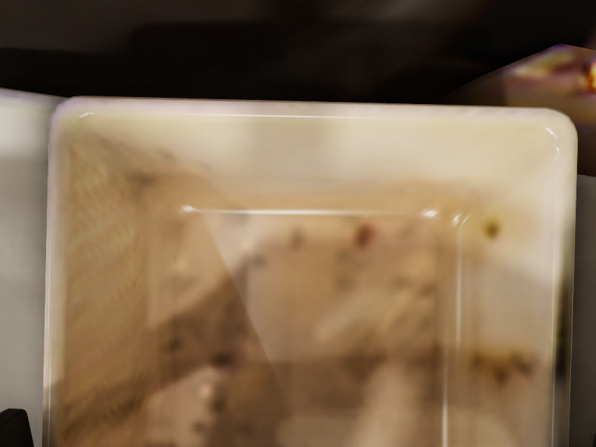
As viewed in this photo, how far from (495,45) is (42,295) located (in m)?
0.115

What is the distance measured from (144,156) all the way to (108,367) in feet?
0.117

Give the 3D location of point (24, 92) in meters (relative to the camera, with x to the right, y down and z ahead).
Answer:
(-0.051, -0.024, 0.131)

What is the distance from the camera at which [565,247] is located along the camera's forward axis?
0.110m

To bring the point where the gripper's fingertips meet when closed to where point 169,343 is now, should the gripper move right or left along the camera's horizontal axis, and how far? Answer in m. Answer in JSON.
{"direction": "left", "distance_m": 0.024}

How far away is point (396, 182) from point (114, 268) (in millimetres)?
50

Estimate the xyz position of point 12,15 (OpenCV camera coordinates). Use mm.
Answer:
(-62, -45, 151)

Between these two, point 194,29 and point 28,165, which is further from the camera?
point 194,29

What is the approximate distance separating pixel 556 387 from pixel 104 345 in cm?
7.3

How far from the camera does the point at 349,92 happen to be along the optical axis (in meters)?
0.174

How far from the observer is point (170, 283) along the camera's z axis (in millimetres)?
127

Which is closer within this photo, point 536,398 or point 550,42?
point 536,398

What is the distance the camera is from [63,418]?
0.360 ft

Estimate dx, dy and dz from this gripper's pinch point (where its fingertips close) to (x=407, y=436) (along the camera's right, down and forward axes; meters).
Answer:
(0.019, 0.003, 0.015)

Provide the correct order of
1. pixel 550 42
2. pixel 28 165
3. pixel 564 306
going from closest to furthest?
pixel 564 306 < pixel 28 165 < pixel 550 42

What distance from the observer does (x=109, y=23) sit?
0.157m

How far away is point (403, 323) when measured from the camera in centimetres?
12.8

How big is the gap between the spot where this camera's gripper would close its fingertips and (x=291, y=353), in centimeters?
2.0

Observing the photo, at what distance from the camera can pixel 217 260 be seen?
0.418ft

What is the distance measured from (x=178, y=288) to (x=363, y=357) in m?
0.036

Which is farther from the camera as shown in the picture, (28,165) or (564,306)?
(28,165)

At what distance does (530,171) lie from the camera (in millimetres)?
114

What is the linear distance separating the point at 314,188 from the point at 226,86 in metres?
0.059

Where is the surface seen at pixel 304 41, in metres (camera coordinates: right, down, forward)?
(0.002, -0.044, 0.171)

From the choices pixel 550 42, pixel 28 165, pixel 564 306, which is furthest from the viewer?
pixel 550 42

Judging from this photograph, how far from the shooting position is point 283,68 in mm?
173
